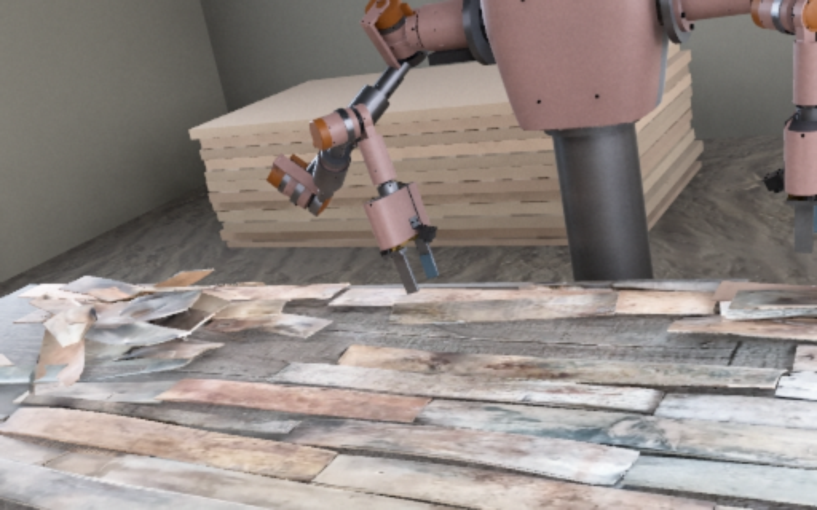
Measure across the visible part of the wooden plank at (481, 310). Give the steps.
True span ≈ 42.4 cm
Edge pixels: (389, 315), (617, 303)
Span in the image = √((617 − 389)² + (315 − 303)²) = 228 px
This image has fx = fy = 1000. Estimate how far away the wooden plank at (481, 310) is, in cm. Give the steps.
Distance from the camera = focal length × true span / span in the image = 1000 × 42.4 / 228 = 186.0 cm
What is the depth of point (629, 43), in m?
1.708
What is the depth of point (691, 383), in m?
1.394
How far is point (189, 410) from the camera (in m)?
1.658
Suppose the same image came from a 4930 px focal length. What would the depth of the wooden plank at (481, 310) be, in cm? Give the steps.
Distance from the camera = focal length × true span / span in the image = 4930 × 42.4 / 228 = 916.8 cm
